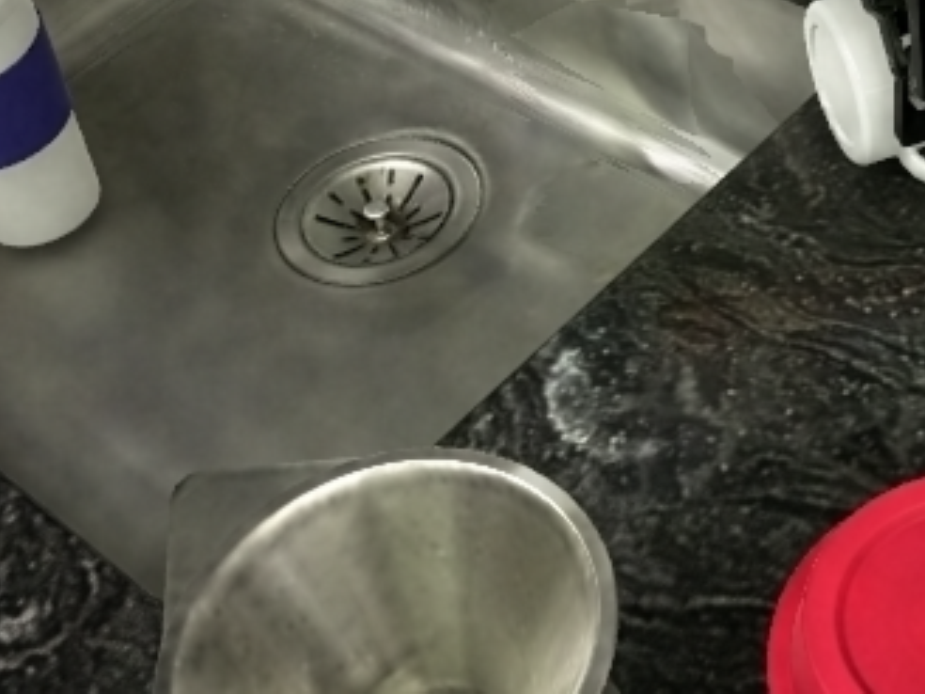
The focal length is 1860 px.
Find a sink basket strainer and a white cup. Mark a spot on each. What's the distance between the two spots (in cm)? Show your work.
Sink basket strainer: pixel (387, 201), depth ≈ 103.9 cm
White cup: pixel (1, 136), depth ≈ 95.5 cm
Difference across the image ≈ 18.9 cm
Depth difference = 103.9 - 95.5 = 8.4 cm
Straight-line distance = sqrt(difference across the image^2 + depth difference^2) = sqrt(18.9^2 + 8.4^2) = 20.7 cm
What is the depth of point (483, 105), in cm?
105.1
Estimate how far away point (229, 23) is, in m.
1.142
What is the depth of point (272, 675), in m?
0.455
